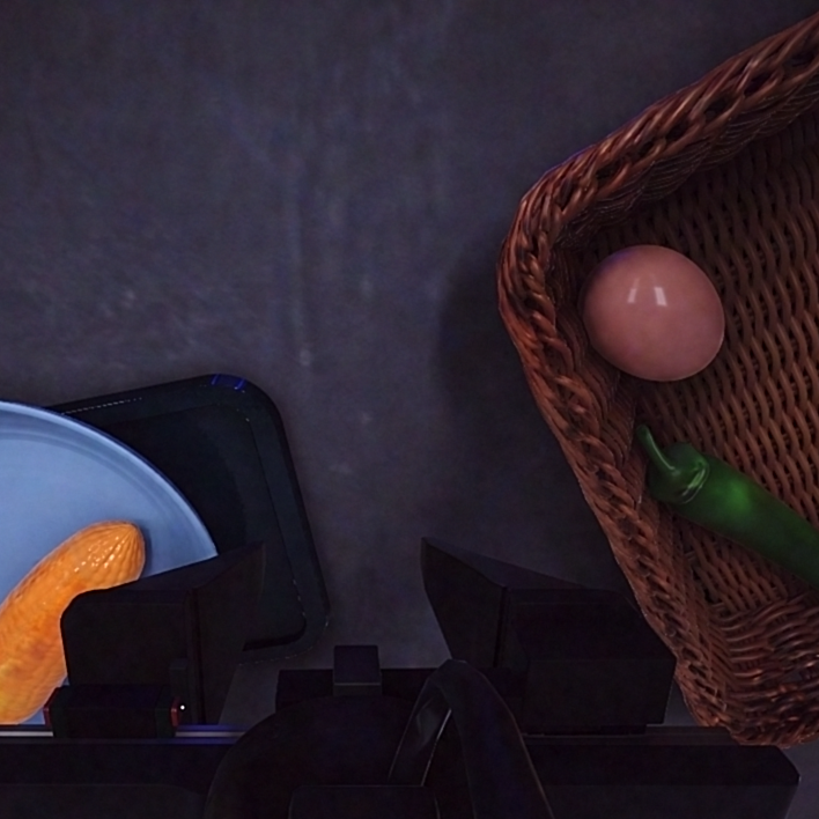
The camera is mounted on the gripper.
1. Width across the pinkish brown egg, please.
5.3 cm, roughly.
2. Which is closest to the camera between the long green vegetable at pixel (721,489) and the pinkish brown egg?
The pinkish brown egg sits closer.
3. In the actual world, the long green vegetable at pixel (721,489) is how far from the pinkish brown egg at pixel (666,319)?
Looks like 8.3 cm.
